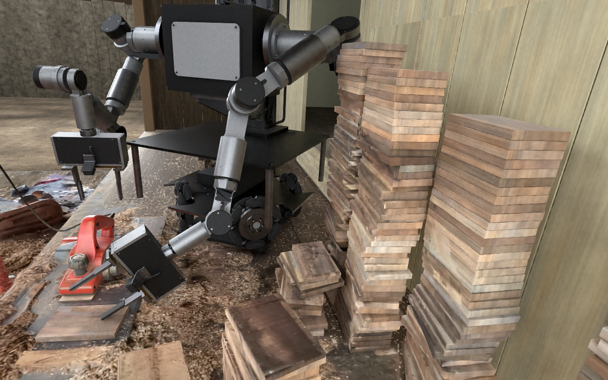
At what distance from the camera does the dark shingle near (291, 352) appear?
A: 48.2 cm
B: 439.0 cm
C: 210.2 cm
D: 100.6 cm
A
Tell me how far into the scene the brown wooden shingle near (56, 330) sits, measured from the camera.
A: 331.8 cm
B: 155.9 cm
C: 73.2 cm
D: 706.4 cm
C
Check whether the distance from the camera to the spot at pixel (505, 324) is below 30 cm.
A: Yes
B: No
B
What's the range from the camera to the spot at pixel (310, 226)?
A: 134.0 cm
B: 286.8 cm
A
What's the range from the camera to the spot at pixel (204, 278)?
A: 97.8 cm
B: 138.8 cm
C: 68.9 cm
D: 48.5 cm
A
Estimate how far from the lens the spot at pixel (32, 186) is.
A: 86.3 cm
B: 134.0 cm
C: 322.7 cm
D: 207.9 cm
D
Camera-to-spot at pixel (301, 86) range?
A: 211.2 cm
B: 96.4 cm
A
